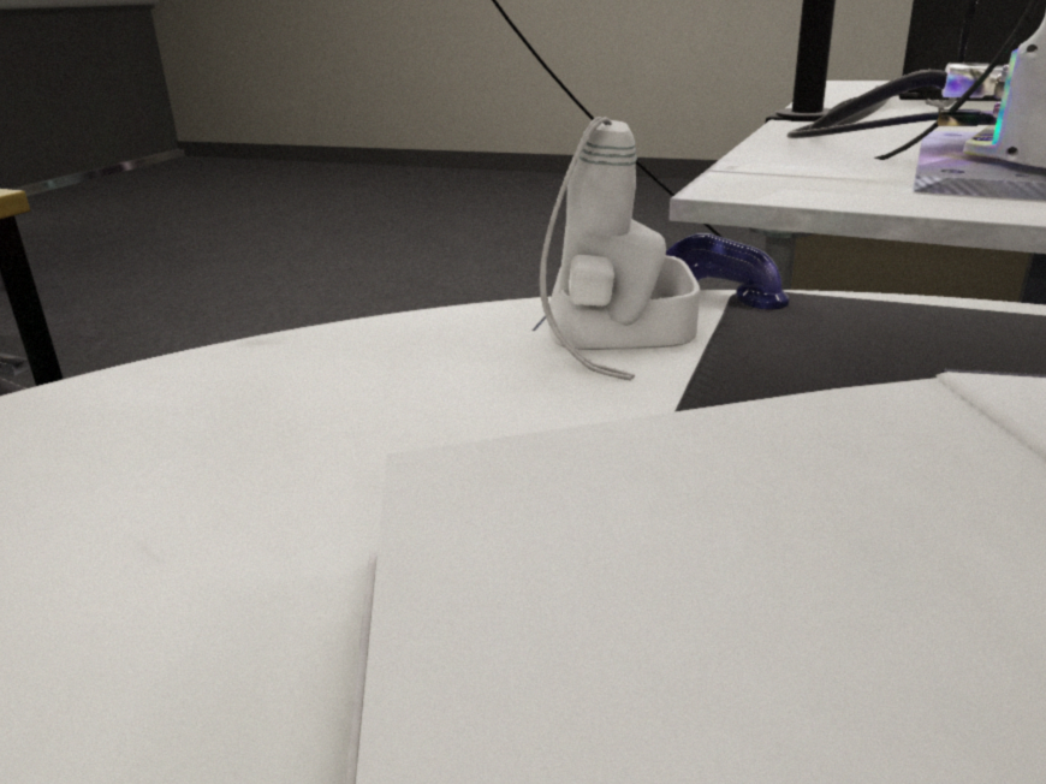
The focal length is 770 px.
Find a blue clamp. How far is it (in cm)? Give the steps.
Pixel: (738, 267)
Endpoints: (678, 240), (787, 294)
Span in pixels = √((787 - 678)² + (294 - 240)²) = 122 px
True span ≈ 7.8 cm
Distance from the camera = focal length × true span / span in pixels = 770 × 7.8 / 122 = 49.2 cm
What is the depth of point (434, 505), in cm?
23.1
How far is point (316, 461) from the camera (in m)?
0.35
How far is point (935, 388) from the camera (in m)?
0.26
